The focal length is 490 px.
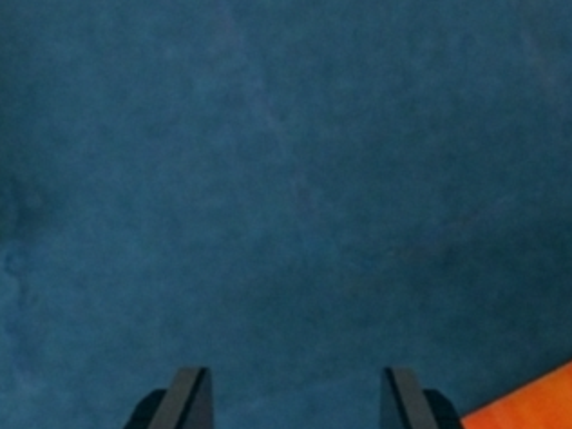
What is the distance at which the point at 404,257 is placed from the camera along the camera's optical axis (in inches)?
9.28

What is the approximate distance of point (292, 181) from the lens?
8.97 inches

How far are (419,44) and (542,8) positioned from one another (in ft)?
0.177

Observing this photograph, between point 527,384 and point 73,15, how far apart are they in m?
0.284

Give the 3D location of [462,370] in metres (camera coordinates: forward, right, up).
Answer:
(0.251, 0.093, -0.082)

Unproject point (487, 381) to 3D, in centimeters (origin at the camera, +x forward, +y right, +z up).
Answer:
(25.3, 10.7, -8.9)

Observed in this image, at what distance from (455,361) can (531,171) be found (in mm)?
104

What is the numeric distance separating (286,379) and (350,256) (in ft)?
0.250

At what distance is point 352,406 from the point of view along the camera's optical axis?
260 millimetres

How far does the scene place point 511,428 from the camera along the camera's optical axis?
23.5 centimetres

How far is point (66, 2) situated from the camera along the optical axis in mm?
211

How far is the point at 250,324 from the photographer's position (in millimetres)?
249

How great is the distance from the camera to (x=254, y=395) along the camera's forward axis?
260mm

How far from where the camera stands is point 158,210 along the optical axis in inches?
9.22

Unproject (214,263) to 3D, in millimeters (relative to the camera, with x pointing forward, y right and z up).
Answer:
(240, -35, -24)

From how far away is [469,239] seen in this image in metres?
0.232

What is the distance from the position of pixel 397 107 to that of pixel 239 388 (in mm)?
165

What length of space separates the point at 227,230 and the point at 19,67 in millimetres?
116

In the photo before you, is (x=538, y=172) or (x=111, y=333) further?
(x=111, y=333)
